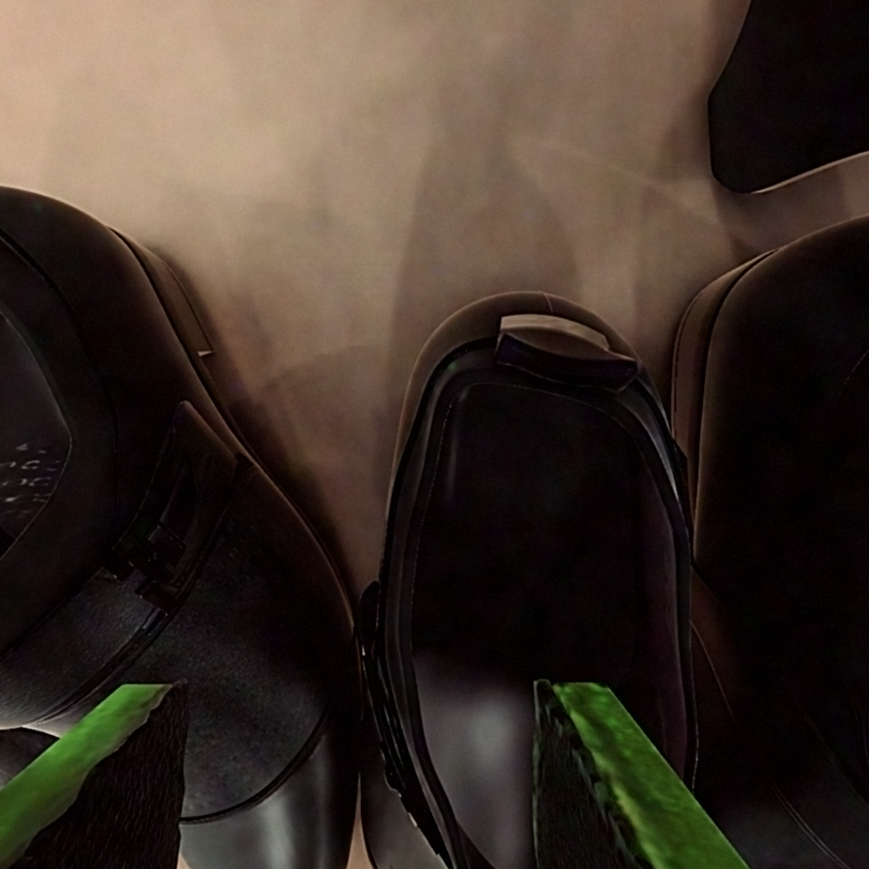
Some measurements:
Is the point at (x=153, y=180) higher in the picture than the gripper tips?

yes

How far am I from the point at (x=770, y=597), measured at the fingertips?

10.2 centimetres

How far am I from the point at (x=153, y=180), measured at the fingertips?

21.5 centimetres

